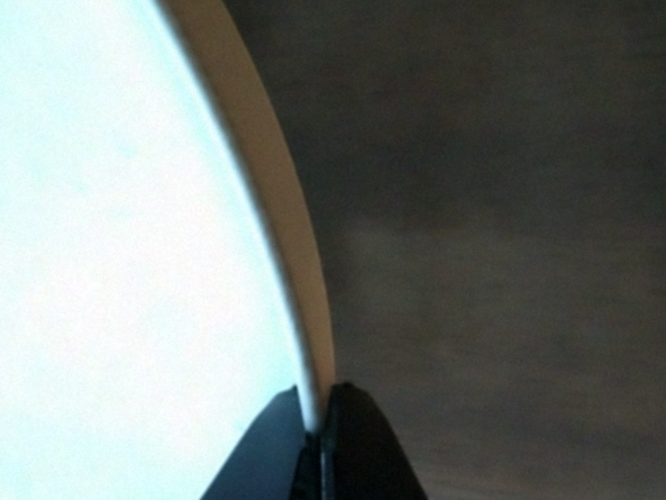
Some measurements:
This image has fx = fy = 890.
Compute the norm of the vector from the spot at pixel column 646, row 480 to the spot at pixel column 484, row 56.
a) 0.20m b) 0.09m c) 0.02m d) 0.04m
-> b
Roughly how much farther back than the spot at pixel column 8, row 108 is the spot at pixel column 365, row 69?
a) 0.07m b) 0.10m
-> a
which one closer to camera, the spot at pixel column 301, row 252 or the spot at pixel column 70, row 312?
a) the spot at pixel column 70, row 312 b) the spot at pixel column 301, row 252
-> b
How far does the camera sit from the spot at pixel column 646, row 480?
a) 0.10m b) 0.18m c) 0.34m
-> b
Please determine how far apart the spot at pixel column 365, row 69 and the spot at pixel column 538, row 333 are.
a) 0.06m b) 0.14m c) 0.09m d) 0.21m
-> a
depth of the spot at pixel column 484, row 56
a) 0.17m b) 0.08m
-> a
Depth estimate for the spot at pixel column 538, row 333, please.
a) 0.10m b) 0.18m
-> b
